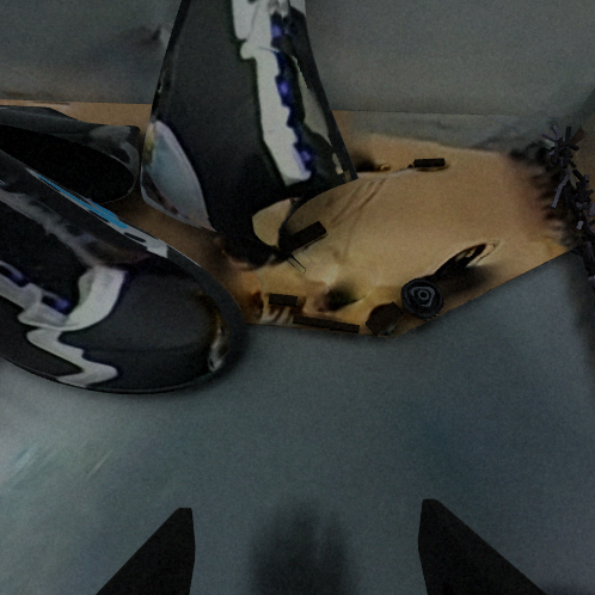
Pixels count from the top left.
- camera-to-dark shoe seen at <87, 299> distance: 0.249 m
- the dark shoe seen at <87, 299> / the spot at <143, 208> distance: 0.122 m
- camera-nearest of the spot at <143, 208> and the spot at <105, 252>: the spot at <105, 252>
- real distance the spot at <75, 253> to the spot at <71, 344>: 0.056 m
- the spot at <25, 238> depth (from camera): 0.236 m
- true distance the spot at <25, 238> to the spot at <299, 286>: 0.176 m
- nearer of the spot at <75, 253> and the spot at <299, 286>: the spot at <75, 253>
